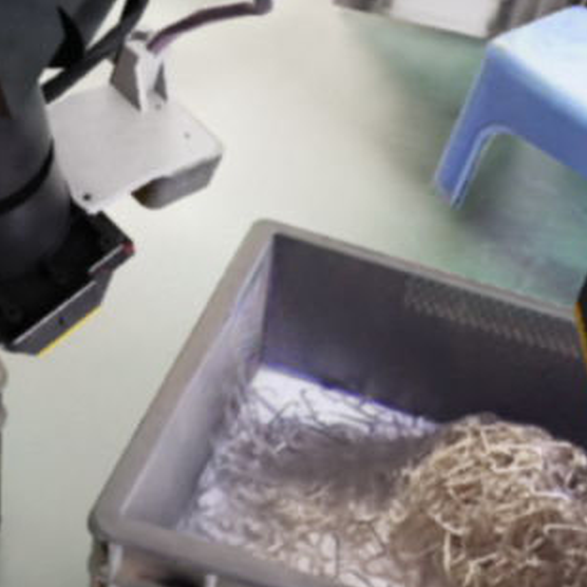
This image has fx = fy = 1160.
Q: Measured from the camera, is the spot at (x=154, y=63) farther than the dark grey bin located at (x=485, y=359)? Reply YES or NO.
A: NO
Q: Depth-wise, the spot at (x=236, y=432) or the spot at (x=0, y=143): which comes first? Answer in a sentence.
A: The spot at (x=0, y=143) is nearer the lens.
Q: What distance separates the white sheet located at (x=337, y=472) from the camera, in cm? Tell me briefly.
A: Somewhere near 69.5 centimetres.
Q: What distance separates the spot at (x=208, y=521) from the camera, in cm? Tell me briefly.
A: 65.9 centimetres from the camera.
